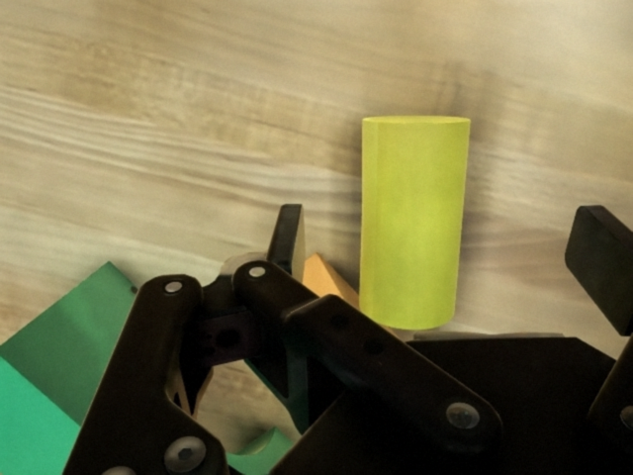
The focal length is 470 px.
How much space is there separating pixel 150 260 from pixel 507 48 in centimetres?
17.2

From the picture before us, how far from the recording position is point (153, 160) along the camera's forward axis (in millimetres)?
198

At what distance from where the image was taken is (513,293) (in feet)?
0.691

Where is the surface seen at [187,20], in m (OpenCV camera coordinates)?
(-0.049, -0.083, 0.181)

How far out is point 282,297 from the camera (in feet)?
0.334

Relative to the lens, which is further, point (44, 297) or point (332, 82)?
point (44, 297)

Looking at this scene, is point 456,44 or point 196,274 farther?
point 196,274

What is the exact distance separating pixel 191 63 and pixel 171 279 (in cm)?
11.0

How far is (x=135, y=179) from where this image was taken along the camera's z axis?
20.1 centimetres

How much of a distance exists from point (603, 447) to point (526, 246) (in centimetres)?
14.7

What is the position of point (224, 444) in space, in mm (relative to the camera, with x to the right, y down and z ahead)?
(-48, 107, 244)

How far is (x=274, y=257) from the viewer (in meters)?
0.121

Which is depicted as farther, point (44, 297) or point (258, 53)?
point (44, 297)

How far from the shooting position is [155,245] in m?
0.211

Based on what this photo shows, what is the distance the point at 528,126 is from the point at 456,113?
0.029 m

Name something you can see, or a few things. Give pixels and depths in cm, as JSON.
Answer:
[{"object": "yellow cylinder", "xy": [406, 240], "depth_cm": 16.5}]

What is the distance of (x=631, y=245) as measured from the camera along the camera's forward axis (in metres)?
0.123

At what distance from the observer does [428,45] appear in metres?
0.180
